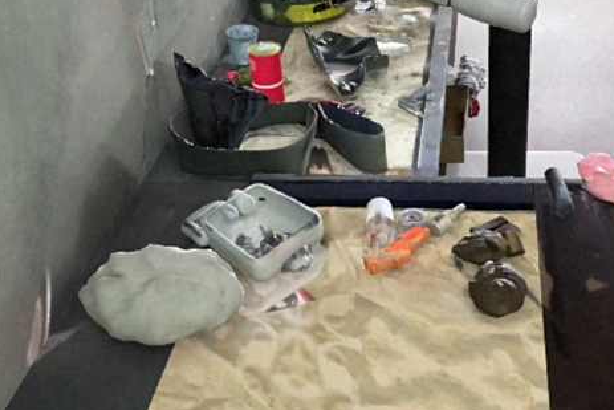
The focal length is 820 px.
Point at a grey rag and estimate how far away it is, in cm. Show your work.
Pixel: (146, 312)
Endpoints: (85, 308), (237, 279)
Size in pixels = sqrt((237 - 85)^2 + (308 - 279)^2) = 155 px
Real size: about 28.2 cm
Distance from the camera = focal length * real size / size in pixels = 820 * 28.2 / 155 = 149.2 cm
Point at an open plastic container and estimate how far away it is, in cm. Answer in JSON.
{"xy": [234, 223], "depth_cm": 181.1}
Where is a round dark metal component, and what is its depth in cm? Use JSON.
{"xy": [497, 280], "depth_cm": 153.3}
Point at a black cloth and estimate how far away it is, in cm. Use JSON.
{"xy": [231, 104], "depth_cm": 204.5}
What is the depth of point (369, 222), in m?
1.711
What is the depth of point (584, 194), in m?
1.805
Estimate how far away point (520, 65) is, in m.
2.462
